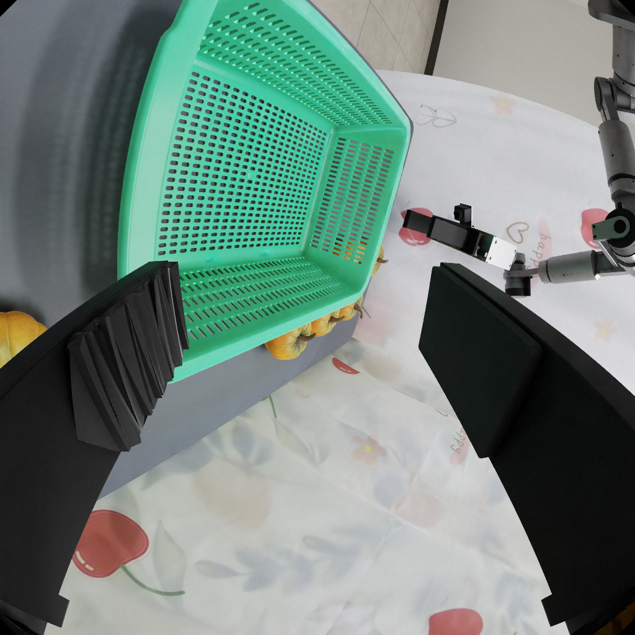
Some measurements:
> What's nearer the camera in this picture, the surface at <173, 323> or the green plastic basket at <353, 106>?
surface at <173, 323>
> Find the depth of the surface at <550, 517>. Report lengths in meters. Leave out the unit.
0.030
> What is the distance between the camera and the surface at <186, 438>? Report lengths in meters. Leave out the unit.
0.373
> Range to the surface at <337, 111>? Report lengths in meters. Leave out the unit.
0.298
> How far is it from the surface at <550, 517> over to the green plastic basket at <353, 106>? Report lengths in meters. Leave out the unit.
0.365
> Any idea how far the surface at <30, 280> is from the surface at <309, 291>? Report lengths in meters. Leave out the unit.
0.278
